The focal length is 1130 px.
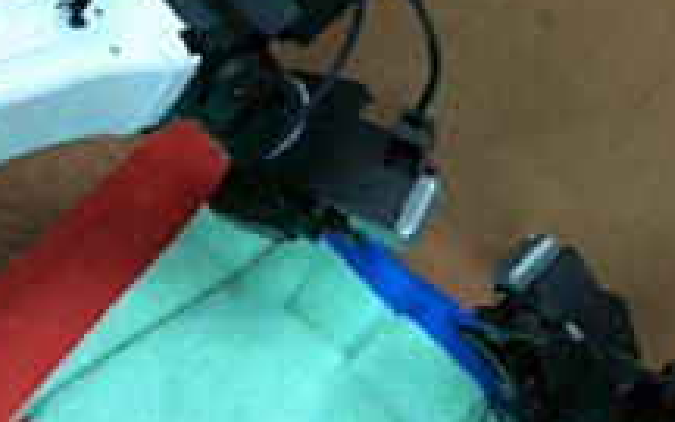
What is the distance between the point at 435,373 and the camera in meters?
0.743

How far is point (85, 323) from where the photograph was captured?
69.8 centimetres

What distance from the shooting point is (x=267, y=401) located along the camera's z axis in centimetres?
71.5

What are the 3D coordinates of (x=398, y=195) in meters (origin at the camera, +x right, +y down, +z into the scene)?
(0.033, -0.008, 0.613)

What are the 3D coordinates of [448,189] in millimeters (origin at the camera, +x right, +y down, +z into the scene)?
(93, -18, 946)

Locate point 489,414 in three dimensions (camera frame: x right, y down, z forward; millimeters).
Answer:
(101, 136, 747)

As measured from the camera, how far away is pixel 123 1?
1.539 ft

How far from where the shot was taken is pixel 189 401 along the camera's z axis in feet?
2.276

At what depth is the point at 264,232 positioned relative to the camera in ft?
2.134

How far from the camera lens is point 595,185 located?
2.831ft

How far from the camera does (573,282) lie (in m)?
0.627

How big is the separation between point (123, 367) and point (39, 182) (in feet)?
0.678

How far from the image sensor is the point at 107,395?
0.675 metres
